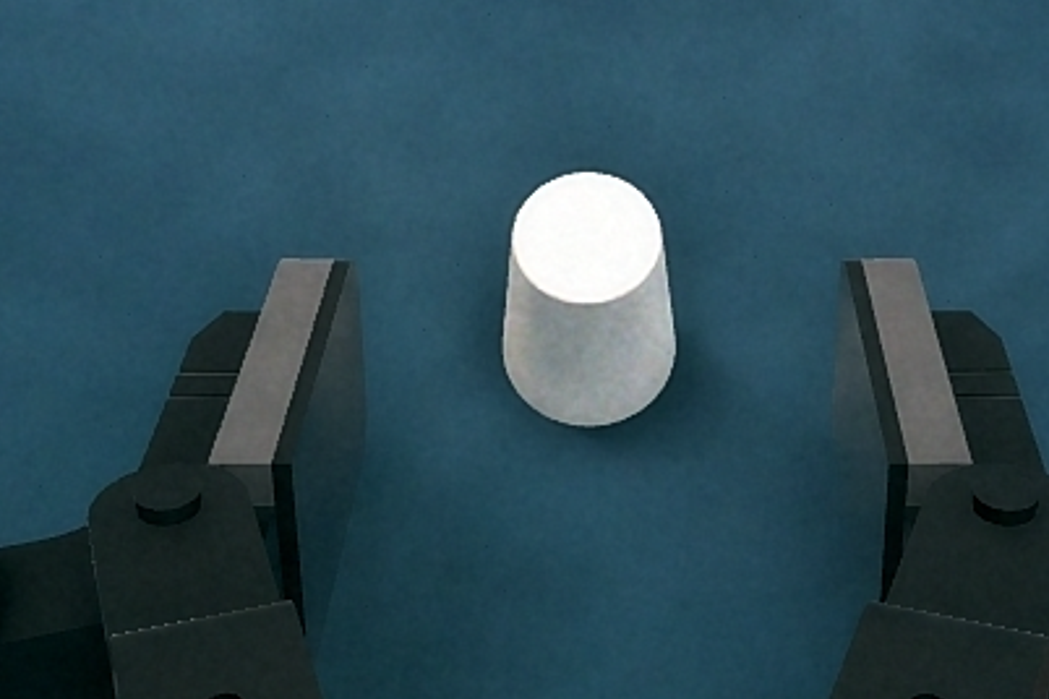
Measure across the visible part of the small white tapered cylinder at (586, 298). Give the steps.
Real span ≈ 1.7 cm
Edge pixels: (506, 298), (669, 298)
Span in the image = 669 − 506 = 163 px
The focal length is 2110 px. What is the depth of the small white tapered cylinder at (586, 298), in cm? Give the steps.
Depth = focal length × real span ÷ span in the image = 2110 × 1.7 ÷ 163 = 22.0 cm
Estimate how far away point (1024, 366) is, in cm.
23.9
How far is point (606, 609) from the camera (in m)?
0.224
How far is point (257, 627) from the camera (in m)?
0.138
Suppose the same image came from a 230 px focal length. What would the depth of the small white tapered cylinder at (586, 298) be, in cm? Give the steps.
Depth = focal length × real span ÷ span in the image = 230 × 1.7 ÷ 163 = 2.4 cm
